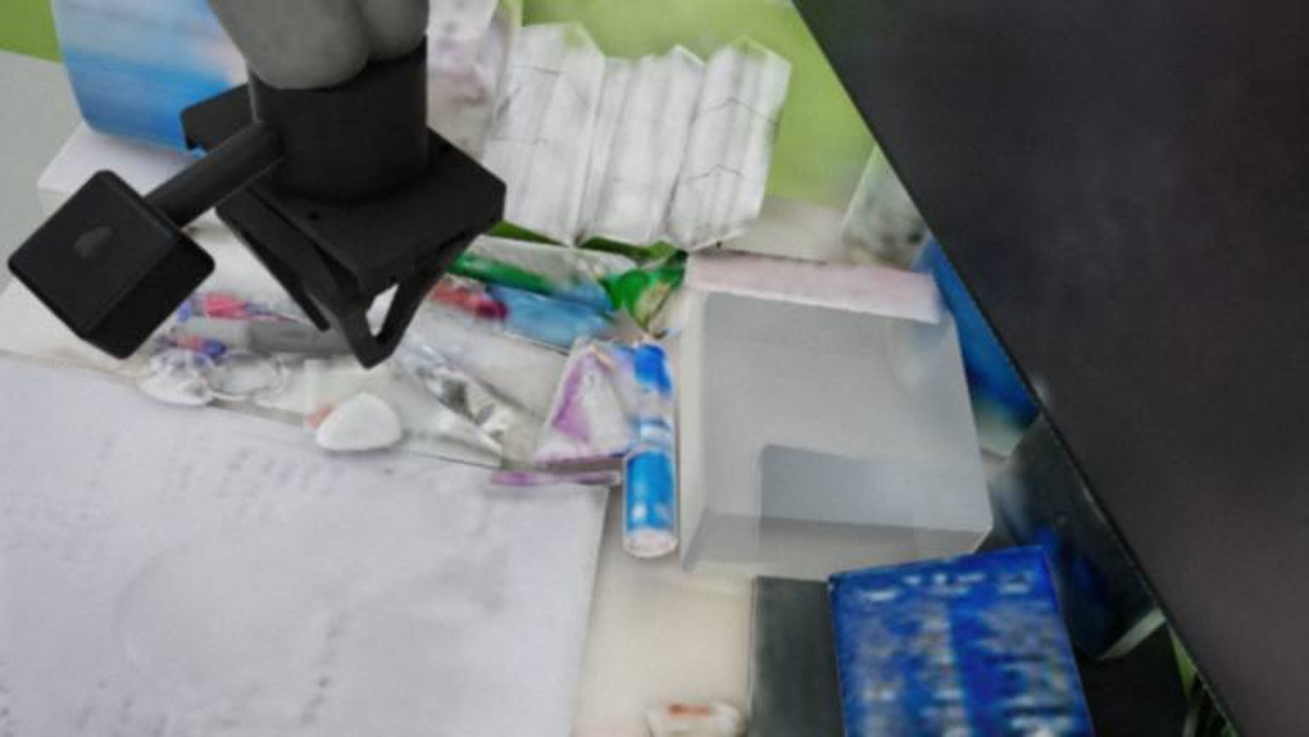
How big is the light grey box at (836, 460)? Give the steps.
Physical span ~ 15.4 cm
Endpoints: (836, 262), (836, 572)
Apparent span = 572 - 262 = 310 px
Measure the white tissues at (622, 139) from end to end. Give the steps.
Physical span ~ 14.1 cm
Endpoints: (490, 128), (773, 152)
Apparent span = sqrt((773 - 490)**2 + (152 - 128)**2) = 284 px
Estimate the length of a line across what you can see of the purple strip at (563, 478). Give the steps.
Physical span ~ 6.1 cm
Endpoints: (489, 478), (622, 478)
Apparent span = 622 - 489 = 133 px
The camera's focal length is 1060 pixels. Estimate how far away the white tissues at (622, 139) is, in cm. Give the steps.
Depth = focal length * physical span / apparent span = 1060 * 14.1 / 284 = 52.6 cm
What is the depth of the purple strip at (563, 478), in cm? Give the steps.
Depth = focal length * physical span / apparent span = 1060 * 6.1 / 133 = 48.6 cm
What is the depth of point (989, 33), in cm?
37.7
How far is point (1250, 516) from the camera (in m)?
0.291
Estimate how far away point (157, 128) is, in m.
0.539
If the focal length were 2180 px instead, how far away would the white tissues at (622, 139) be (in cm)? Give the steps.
Depth = focal length * physical span / apparent span = 2180 * 14.1 / 284 = 108.2 cm
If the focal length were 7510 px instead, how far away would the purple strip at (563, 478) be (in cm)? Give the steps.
Depth = focal length * physical span / apparent span = 7510 * 6.1 / 133 = 344.4 cm
